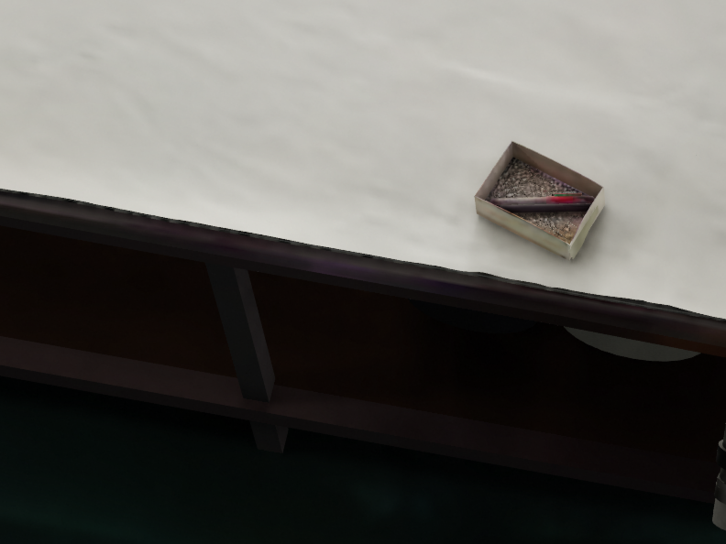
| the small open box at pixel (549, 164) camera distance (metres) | 4.48 |
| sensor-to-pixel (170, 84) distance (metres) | 4.61 |
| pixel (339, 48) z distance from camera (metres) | 4.62 |
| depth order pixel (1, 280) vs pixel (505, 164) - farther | pixel (1, 280) |
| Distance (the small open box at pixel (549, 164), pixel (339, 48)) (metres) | 0.34 |
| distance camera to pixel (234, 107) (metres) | 4.59 |
